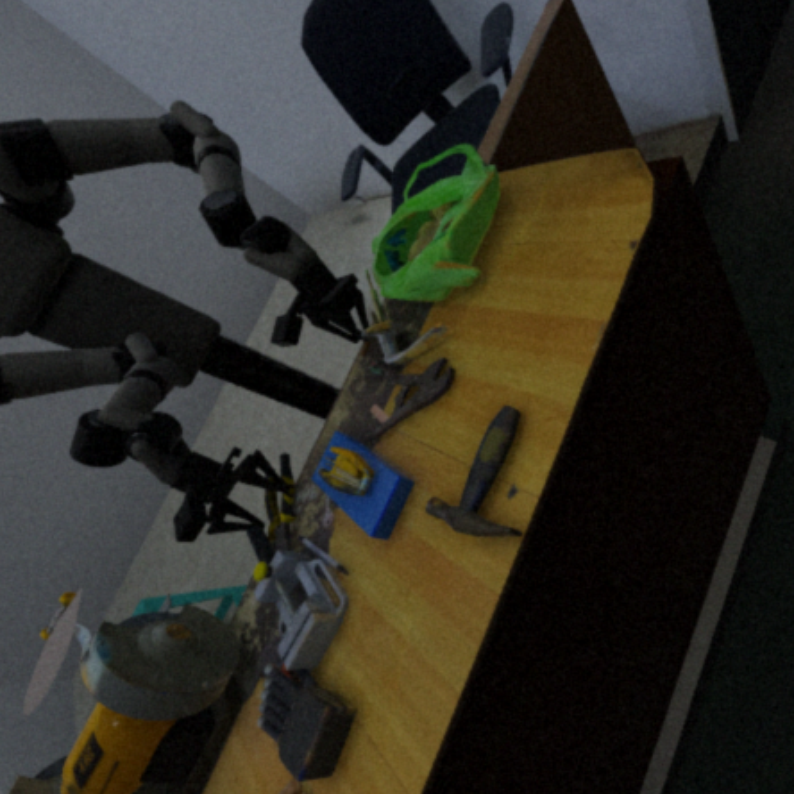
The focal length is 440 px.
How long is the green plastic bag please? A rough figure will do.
24 cm
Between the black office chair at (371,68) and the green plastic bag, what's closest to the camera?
The green plastic bag
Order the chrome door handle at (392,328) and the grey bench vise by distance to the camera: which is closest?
The grey bench vise
